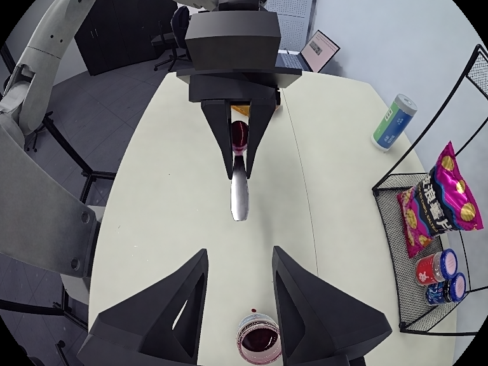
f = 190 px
Which way is the pink chips bag seen at (x=433, y=213) from the fingertips, left or right, and how far?
a. 30.1 centimeters right b. 30.1 centimeters left
Answer:
a
remaining TCP advance to the pink chips bag seen at (x=433, y=213)?
a. 16.1 centimeters b. 7.5 centimeters
Answer:
b
Is the open jam jar seen at (x=258, y=329) less than 10 centimeters from the gripper's fingertips?
a. No b. Yes
Answer:
a
